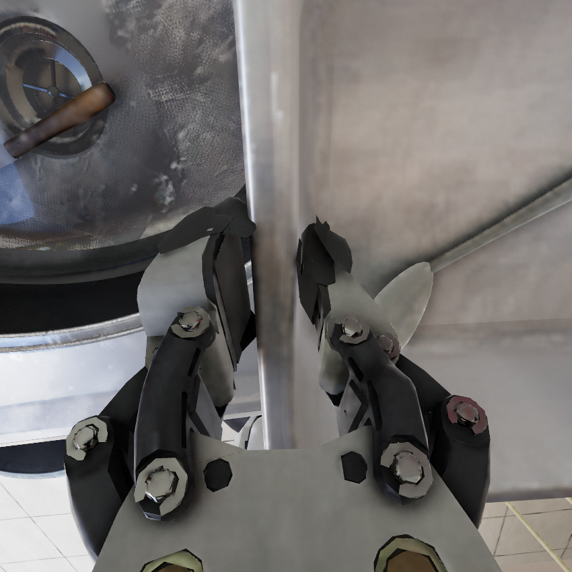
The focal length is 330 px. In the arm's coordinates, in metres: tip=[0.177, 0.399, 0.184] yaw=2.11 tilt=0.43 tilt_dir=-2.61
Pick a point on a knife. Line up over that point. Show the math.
Knife: at (53, 122)
Where the gripper would land: (268, 171)
Gap right in the image ≈ -0.178 m
Gap up in the image ≈ 0.046 m
Image right, in the arm's axes = (cos(yaw), sin(yaw)) = (cos(2.11), sin(2.11)) = (-0.513, 0.858)
Image up, in the arm's axes = (-sin(yaw), cos(yaw)) = (-0.858, -0.513)
Move = gap right · image right + gap up · image up = -0.178 · (-0.513, 0.858) + 0.046 · (-0.858, -0.513) = (0.052, -0.176) m
Goal = tip + move = (0.177, 0.399) + (0.052, -0.176) = (0.229, 0.223) m
Distance to move = √(0.052² + (-0.176)²) = 0.184 m
Lined up before the move (within 0.02 m)? 0.184 ≥ 0.02, so no
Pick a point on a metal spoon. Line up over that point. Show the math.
Metal spoon: at (410, 309)
Where the gripper would land: (268, 171)
Gap right in the image ≈ 0.083 m
Gap up in the image ≈ -0.068 m
Image right, in the arm's axes = (cos(yaw), sin(yaw)) = (cos(2.11), sin(2.11)) = (-0.513, 0.858)
Image up, in the arm's axes = (-sin(yaw), cos(yaw)) = (-0.858, -0.513)
Move = gap right · image right + gap up · image up = 0.083 · (-0.513, 0.858) + (-0.068) · (-0.858, -0.513) = (0.016, 0.106) m
Goal = tip + move = (0.177, 0.399) + (0.016, 0.106) = (0.193, 0.505) m
Distance to move = √(0.016² + 0.106²) = 0.107 m
Lined up before the move (within 0.02 m)? 0.107 ≥ 0.02, so no
